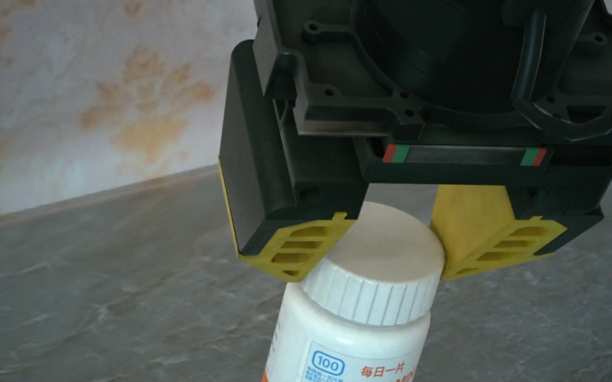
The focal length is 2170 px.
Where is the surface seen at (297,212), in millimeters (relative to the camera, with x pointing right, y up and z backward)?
(-2, -6, -566)

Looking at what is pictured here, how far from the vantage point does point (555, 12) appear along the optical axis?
20.36 inches

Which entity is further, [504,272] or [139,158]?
[139,158]

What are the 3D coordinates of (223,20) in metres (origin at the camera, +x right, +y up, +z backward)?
(-0.036, 0.074, -0.942)

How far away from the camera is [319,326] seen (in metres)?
0.623

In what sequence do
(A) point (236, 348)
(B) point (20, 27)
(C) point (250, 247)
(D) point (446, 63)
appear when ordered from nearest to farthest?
(D) point (446, 63) → (C) point (250, 247) → (A) point (236, 348) → (B) point (20, 27)

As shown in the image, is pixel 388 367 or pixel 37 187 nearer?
pixel 388 367

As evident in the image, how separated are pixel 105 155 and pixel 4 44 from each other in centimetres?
7.3

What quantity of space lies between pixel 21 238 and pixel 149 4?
0.374 ft

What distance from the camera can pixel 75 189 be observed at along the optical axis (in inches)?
37.51

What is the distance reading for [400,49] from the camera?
1.776ft

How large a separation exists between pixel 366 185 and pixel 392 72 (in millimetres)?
32

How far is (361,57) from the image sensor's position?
1.821ft

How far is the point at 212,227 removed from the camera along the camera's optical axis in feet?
3.019

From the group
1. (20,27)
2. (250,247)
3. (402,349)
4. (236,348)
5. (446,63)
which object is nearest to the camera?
(446,63)

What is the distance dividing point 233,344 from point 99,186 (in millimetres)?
144

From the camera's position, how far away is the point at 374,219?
636 mm

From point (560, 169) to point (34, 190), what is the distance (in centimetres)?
42.2

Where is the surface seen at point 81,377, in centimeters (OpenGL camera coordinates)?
(-8.6, -7.2, -83.0)

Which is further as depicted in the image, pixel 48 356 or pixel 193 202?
pixel 193 202

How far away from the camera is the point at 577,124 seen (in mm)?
508

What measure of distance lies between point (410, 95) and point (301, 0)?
4.2 centimetres

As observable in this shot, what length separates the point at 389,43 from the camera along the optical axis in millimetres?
543
